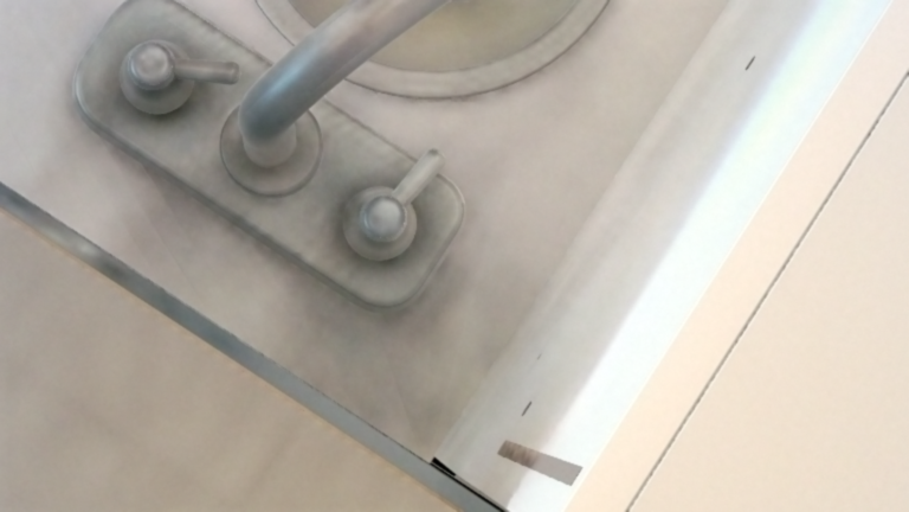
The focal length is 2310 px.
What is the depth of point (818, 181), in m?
0.510
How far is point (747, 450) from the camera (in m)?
0.506
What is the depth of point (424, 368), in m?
0.895
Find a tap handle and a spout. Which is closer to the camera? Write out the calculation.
Tap handle: at (150, 65), depth ≈ 82.9 cm
Spout: at (279, 114), depth ≈ 75.0 cm
Comparison: 75.0 < 82.9
Answer: spout
